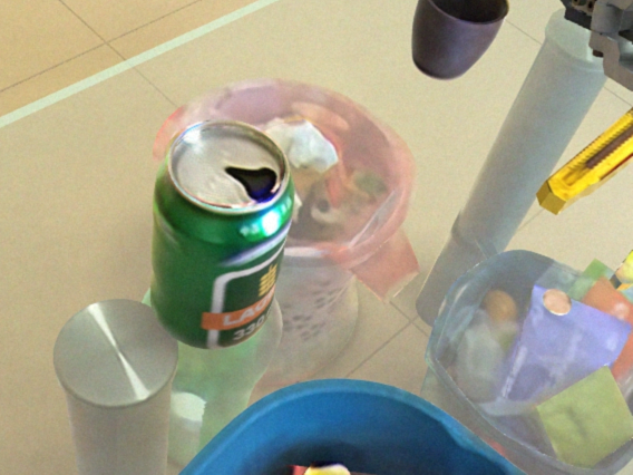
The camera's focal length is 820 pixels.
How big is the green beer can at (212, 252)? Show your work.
Actual size ≈ 11.9 cm
Edges: (194, 346), (239, 121)
Apparent size = √((239 - 194)² + (346 - 121)²) = 229 px
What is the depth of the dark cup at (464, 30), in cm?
56.6
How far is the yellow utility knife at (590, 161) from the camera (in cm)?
53.3
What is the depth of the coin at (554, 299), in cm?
46.5
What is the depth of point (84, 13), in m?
1.242
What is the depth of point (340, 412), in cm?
34.5
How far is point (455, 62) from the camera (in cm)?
57.6
